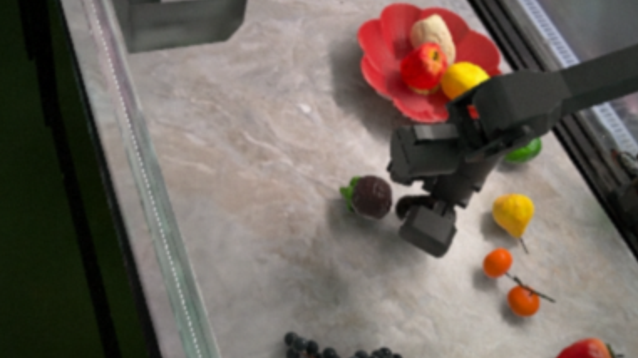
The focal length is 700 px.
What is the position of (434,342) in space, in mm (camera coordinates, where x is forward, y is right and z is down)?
(929, 149, 211)

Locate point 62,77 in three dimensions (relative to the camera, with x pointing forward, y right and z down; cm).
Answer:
(190.5, -70.4, -27.8)

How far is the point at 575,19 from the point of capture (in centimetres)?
133.4

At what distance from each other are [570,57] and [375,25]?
1.256 ft

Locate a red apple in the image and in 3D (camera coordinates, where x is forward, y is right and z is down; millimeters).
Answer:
(426, 74), at (1092, 166, -163)

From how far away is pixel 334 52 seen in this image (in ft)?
3.77

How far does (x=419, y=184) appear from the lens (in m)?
1.05

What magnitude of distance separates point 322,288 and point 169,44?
0.41 meters

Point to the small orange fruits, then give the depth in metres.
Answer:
(498, 268), 0.967 metres

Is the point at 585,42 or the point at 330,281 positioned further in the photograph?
the point at 585,42

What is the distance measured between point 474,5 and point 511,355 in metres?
0.66

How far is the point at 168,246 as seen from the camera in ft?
1.64

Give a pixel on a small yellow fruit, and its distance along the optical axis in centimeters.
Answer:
[509, 209], 100.6 centimeters

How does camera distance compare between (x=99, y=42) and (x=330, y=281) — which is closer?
(x=99, y=42)

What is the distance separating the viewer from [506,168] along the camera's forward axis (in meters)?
1.11

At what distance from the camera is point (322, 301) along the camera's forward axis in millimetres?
920

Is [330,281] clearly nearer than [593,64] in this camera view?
No

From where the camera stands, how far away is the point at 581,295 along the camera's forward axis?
40.16 inches

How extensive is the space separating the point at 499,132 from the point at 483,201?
0.33 metres

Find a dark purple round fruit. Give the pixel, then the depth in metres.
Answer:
(372, 203), 0.953 metres

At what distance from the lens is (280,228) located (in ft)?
3.15
